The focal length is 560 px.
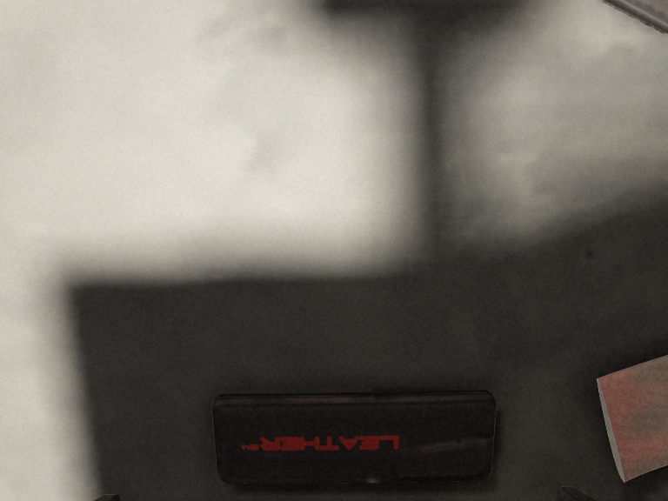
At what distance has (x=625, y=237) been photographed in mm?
121

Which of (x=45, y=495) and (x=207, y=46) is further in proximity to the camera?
(x=45, y=495)

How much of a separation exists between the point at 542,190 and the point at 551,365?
0.04 m

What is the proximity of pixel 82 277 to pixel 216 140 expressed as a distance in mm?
43

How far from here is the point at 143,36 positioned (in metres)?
0.11

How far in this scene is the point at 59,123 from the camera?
0.373 feet

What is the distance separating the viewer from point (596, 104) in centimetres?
11.3

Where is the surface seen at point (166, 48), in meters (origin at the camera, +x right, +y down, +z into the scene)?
(-0.033, -0.040, 0.110)

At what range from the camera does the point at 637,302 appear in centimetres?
12.5

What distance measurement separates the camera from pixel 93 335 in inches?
5.00

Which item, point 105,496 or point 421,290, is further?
point 421,290

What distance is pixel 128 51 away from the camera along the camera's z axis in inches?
4.32

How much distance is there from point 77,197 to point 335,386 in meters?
0.07

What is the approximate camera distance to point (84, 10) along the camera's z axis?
108 millimetres

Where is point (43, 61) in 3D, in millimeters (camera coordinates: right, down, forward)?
(-58, -37, 110)

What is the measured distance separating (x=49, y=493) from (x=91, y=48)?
107 mm
